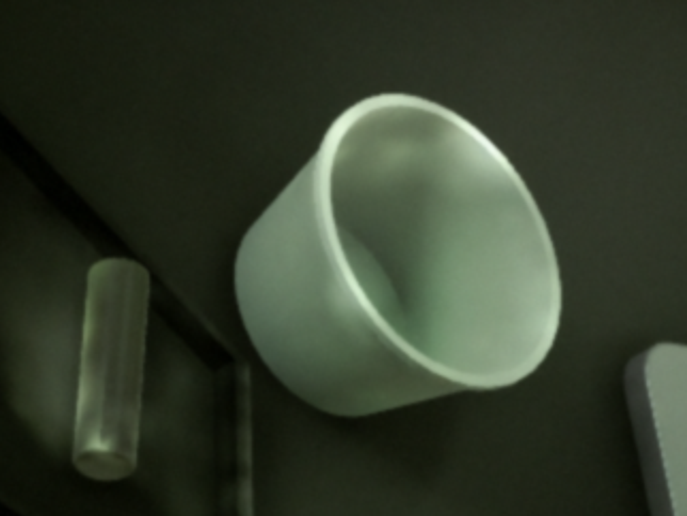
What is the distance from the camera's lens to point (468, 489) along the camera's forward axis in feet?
2.937

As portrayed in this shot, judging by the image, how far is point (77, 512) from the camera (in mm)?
813

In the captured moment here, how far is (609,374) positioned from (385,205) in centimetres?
7.7

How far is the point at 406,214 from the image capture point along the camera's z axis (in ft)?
2.936

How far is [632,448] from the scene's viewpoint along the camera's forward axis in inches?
36.86

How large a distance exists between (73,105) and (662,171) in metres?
0.176

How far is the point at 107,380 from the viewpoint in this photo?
2.684 feet

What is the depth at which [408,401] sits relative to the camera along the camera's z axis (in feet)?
2.847

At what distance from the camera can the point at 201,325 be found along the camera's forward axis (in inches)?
33.34

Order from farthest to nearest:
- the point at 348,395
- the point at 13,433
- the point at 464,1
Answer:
the point at 464,1 > the point at 348,395 > the point at 13,433

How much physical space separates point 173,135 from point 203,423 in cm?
6.8

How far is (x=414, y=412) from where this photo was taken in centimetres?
89.4

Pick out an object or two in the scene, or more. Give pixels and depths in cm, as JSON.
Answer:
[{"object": "grey cylinder", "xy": [122, 284], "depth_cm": 83.0}, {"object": "cup", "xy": [387, 205], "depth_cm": 89.4}]

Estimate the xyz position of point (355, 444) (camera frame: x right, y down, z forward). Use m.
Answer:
(0.002, 0.038, 0.878)

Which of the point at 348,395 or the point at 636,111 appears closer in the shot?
the point at 348,395

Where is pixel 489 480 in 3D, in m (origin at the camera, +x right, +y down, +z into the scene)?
(0.031, 0.047, 0.901)

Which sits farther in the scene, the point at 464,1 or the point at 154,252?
the point at 464,1
